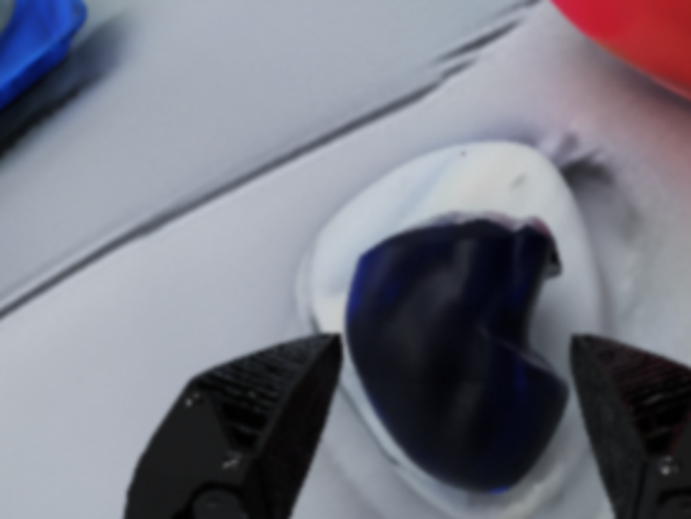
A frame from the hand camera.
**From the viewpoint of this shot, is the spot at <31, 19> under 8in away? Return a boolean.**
False

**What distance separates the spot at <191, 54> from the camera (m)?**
Approximately 0.315m.

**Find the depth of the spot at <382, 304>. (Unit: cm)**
The spot at <382, 304> sits about 18.8cm away.

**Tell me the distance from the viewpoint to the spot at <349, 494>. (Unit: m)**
About 0.210m.

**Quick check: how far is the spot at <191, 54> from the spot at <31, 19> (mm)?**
My estimate is 152mm.

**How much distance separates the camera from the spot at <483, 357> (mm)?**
173mm or so.

